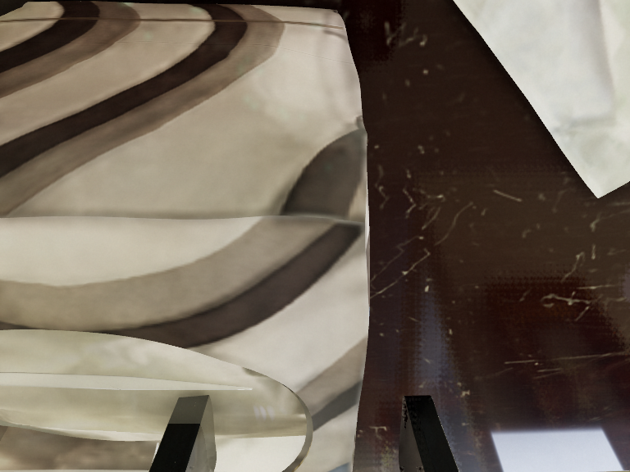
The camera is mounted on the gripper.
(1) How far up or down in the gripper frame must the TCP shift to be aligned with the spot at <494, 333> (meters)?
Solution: down 0.068 m
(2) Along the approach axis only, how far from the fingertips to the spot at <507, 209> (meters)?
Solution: approx. 0.120 m
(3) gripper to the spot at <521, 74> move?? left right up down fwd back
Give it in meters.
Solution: right 0.080 m, up 0.078 m and forward 0.094 m
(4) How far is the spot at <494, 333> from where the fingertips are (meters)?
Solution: approx. 0.193 m
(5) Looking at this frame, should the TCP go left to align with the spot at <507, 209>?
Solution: no
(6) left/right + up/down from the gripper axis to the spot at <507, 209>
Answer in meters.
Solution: right 0.094 m and up 0.017 m
